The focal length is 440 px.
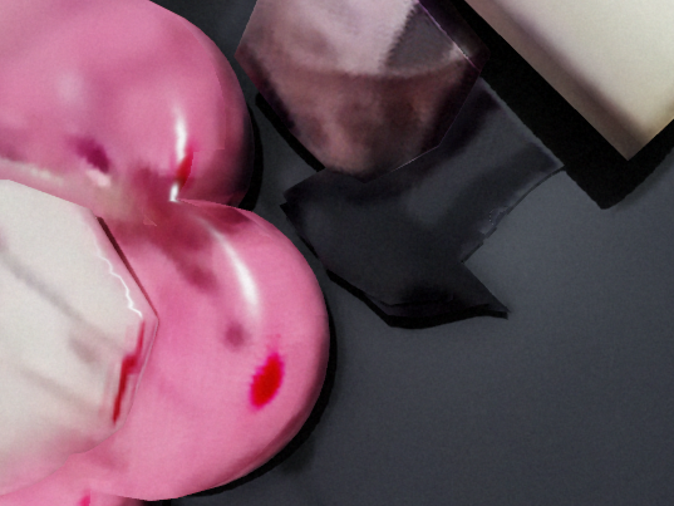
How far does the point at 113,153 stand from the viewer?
0.331 feet

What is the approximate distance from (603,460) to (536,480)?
0.051 feet

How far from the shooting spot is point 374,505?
9.4 centimetres

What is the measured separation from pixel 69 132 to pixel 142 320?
41 millimetres

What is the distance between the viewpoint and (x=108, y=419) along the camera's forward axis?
0.298 feet

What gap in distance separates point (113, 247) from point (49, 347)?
0.021m

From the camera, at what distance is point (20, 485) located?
0.306ft

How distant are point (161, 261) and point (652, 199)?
10.5 cm

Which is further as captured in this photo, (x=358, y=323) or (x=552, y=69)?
(x=358, y=323)

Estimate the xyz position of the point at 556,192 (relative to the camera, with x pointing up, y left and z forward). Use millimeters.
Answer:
(14, -52, 94)

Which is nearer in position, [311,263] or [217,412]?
[217,412]

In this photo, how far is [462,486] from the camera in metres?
0.089

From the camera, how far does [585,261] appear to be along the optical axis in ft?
0.294

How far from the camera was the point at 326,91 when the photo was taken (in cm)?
10.2

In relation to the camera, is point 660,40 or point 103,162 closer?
point 660,40

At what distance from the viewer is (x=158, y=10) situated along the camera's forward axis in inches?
4.11

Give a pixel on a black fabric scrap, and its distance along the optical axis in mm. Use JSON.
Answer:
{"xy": [404, 231], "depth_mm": 97}

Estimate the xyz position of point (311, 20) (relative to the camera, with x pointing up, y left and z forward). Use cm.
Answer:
(5.0, 0.2, 10.5)
